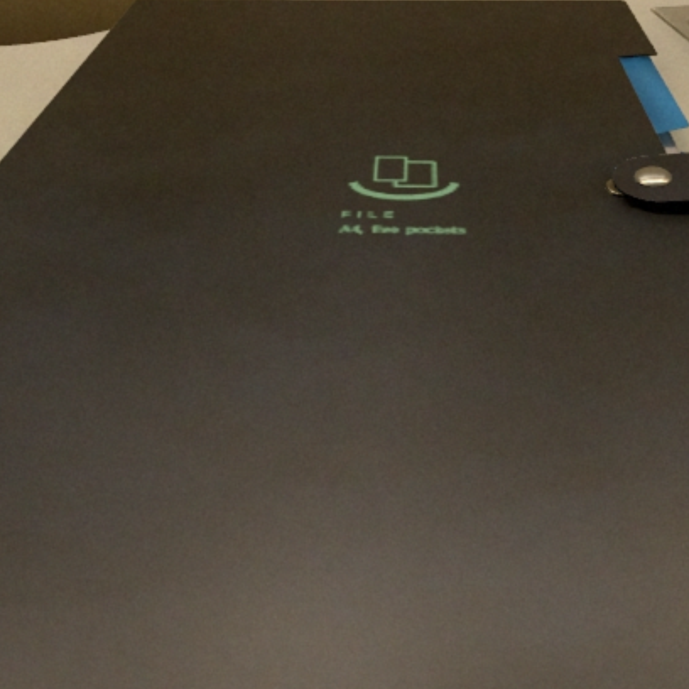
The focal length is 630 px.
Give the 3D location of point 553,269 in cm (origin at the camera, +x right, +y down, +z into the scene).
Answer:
(5.7, -2.0, 16.8)

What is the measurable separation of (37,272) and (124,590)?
0.102 meters

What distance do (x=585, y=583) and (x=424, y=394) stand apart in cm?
5.2

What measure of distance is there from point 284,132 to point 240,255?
0.231 ft

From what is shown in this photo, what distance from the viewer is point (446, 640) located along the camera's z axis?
0.102 metres

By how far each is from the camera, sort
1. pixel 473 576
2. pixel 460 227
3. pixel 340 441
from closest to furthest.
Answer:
1. pixel 473 576
2. pixel 340 441
3. pixel 460 227

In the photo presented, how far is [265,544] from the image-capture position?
0.117 meters

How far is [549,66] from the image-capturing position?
0.258 metres

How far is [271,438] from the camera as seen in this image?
0.441ft

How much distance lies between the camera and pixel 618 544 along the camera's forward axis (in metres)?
0.111

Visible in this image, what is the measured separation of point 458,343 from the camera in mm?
151

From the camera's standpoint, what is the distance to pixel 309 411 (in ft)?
0.456

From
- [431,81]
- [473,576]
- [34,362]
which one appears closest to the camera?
[473,576]

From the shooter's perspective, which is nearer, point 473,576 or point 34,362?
point 473,576

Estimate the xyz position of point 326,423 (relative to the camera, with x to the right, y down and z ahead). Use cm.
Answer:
(-0.4, 1.7, 13.6)

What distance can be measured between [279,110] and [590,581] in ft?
0.650

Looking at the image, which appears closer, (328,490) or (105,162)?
(328,490)

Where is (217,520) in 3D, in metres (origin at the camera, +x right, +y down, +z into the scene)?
(-0.025, 0.034, 0.121)

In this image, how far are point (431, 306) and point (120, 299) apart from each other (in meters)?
0.081

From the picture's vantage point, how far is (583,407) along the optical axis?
13.5 centimetres

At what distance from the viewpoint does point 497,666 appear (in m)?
0.098

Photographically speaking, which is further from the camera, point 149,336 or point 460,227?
point 460,227

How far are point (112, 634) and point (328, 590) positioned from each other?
3.7 centimetres
